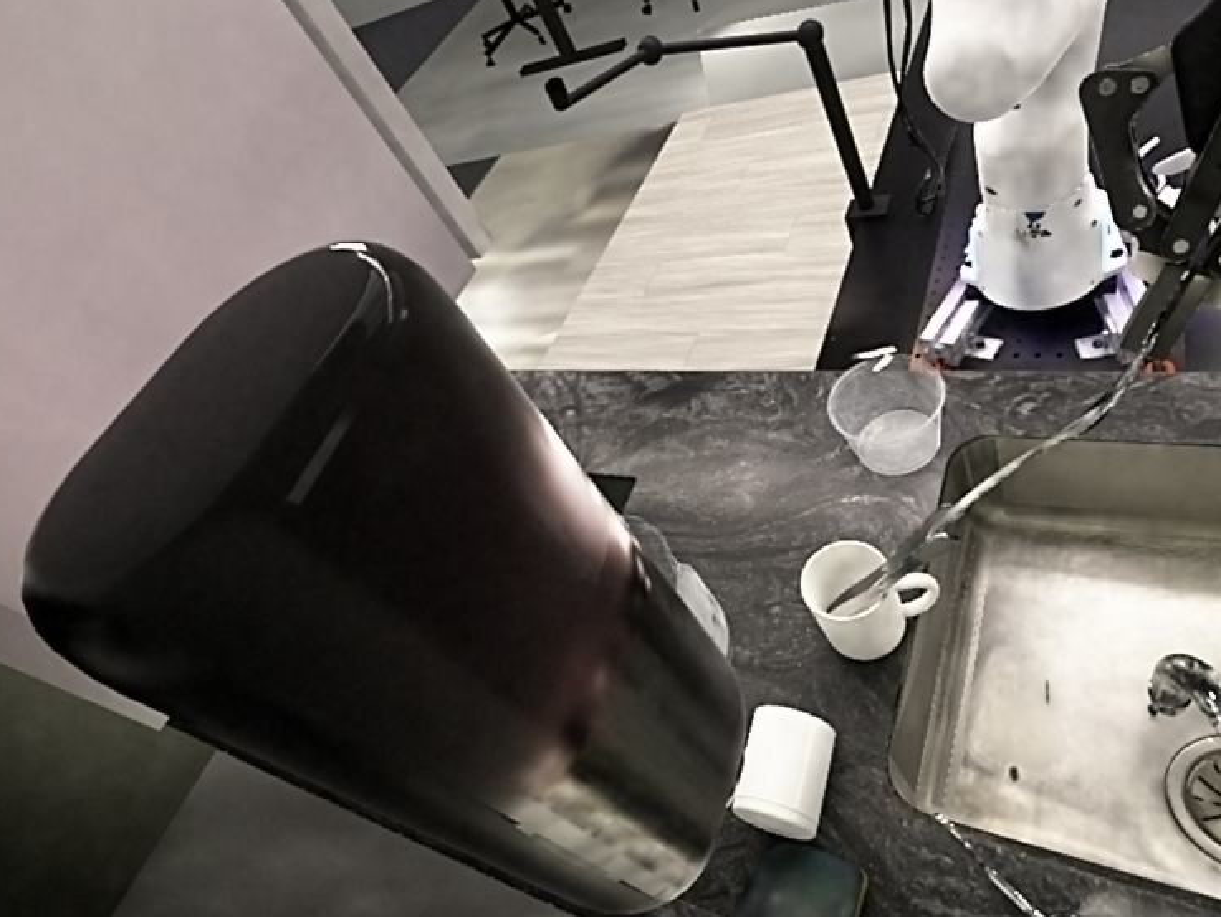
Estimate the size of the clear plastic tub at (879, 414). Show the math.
Physical size ≈ 12.6 cm
Edge pixels: (878, 471), (891, 354)
Size in pixels = √((891 - 878)² + (471 - 354)²) = 118 px
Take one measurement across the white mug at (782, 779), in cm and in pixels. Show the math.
Physical size ≈ 10.6 cm
Edge pixels: (771, 832), (798, 711)
Size in pixels = √((798 - 771)² + (832 - 711)²) = 124 px
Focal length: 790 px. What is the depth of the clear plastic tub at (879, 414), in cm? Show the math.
Depth = focal length × physical size / size in pixels = 790 × 12.6 / 118 = 84.4 cm
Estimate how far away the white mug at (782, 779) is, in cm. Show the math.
Depth = focal length × physical size / size in pixels = 790 × 10.6 / 124 = 67.5 cm
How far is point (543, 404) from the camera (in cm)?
116.0
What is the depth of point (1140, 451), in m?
0.76
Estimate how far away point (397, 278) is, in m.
0.21
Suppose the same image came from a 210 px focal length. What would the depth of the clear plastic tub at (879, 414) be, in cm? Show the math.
Depth = focal length × physical size / size in pixels = 210 × 12.6 / 118 = 22.4 cm
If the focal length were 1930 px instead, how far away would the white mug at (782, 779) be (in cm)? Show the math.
Depth = focal length × physical size / size in pixels = 1930 × 10.6 / 124 = 165.0 cm
